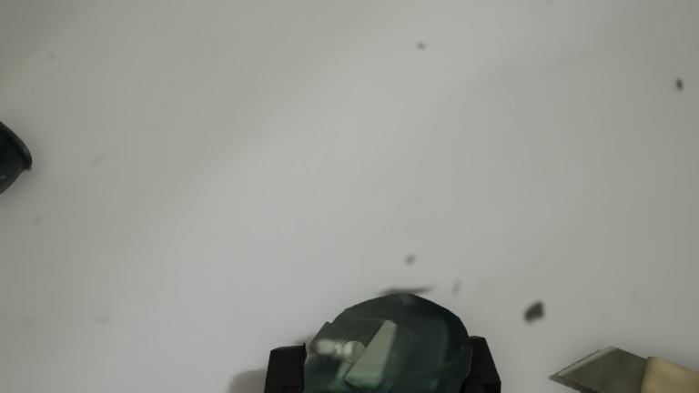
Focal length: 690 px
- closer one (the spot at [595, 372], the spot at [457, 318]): The spot at [457, 318]
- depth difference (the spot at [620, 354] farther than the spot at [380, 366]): 4.0 centimetres
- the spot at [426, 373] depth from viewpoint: 15.6 centimetres
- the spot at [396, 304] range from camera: 16.7 centimetres
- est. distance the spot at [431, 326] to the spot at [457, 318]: 0.6 centimetres
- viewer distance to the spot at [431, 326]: 16.2 centimetres
